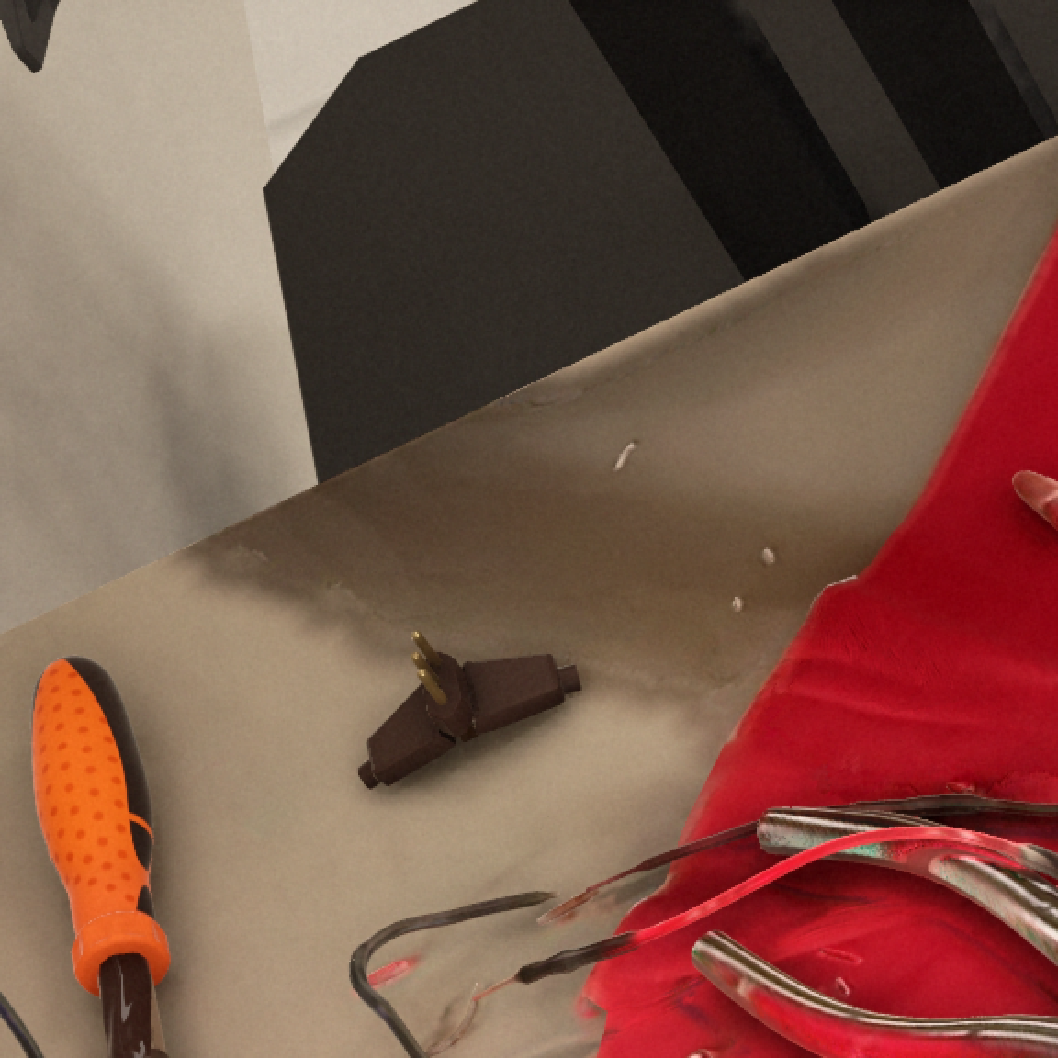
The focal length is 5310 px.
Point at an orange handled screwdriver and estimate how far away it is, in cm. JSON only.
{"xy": [125, 956], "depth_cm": 145.5}
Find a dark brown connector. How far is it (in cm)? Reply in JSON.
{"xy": [495, 697], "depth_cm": 147.2}
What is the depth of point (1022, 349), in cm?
149.5
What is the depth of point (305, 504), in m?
1.574
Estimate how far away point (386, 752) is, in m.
1.480
